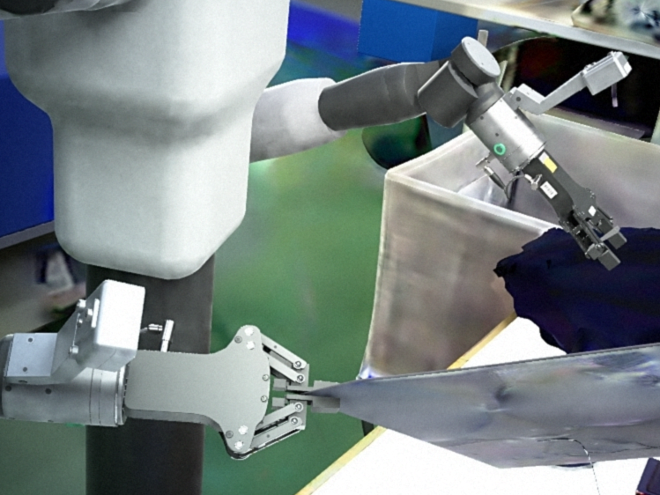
Taking 8 feet as the threshold, is the dark flat block at column 659, row 483 beyond it from the camera?
=> no
I want to know how far the spot at pixel column 447, row 363 is from the dark flat block at column 659, row 483. Answer in a sentence.
=> The straight-line distance between the spot at pixel column 447, row 363 and the dark flat block at column 659, row 483 is 2.4 feet.
Which is closer: the spot at pixel column 553, row 230, the spot at pixel column 498, row 166? Answer in a sentence.
=> Of the spot at pixel column 553, row 230 and the spot at pixel column 498, row 166, the camera is closer to the spot at pixel column 553, row 230.
